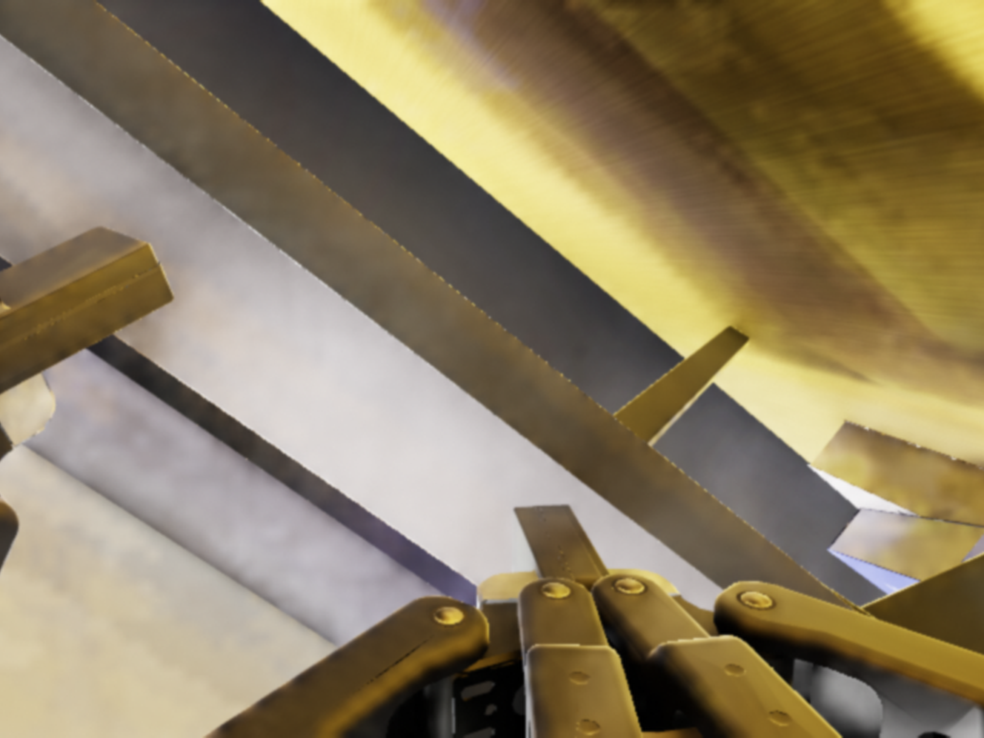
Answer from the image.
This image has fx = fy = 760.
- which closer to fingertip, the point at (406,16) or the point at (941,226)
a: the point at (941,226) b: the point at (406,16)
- a
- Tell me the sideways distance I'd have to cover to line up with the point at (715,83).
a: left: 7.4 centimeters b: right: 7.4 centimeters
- b
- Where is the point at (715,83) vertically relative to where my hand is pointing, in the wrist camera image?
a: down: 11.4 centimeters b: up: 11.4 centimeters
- b
